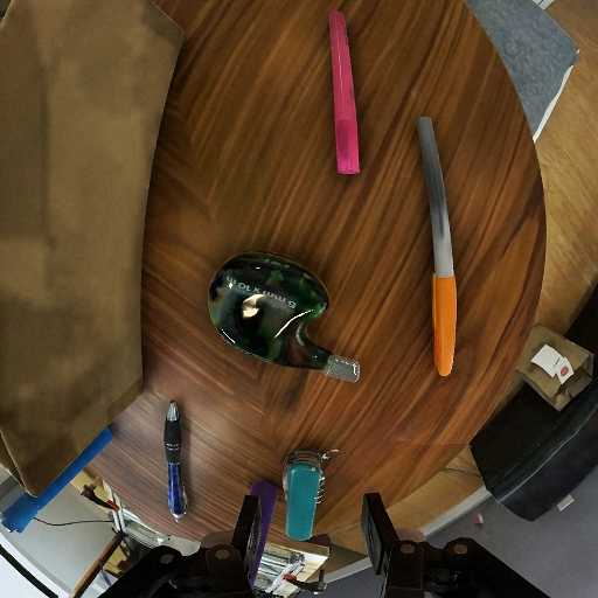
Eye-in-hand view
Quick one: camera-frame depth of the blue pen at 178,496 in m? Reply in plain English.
That's 0.183 meters.
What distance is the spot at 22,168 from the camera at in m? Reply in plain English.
It's about 0.060 meters away.
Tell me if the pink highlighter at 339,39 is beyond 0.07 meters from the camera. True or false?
True
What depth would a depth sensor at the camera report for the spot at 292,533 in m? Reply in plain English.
Its depth is about 0.170 meters.
